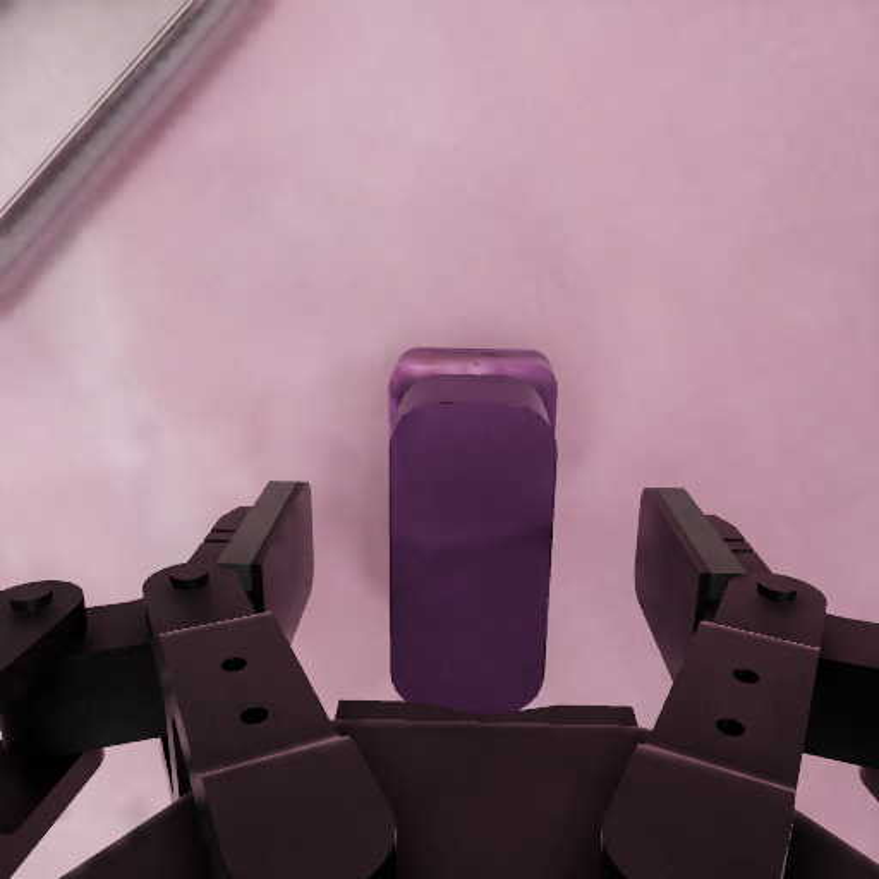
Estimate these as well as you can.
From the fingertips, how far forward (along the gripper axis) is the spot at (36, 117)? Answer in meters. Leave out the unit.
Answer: 0.016
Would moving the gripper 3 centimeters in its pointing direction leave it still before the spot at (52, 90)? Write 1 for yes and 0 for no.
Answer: 0
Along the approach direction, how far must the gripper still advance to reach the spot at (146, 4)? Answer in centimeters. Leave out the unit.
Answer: 1.5
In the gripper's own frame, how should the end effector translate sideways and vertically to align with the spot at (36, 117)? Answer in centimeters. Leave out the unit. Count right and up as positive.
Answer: [-7.8, 7.3]
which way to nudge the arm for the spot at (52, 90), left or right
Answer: left
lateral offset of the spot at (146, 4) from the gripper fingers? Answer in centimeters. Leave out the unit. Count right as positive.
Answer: -5.7
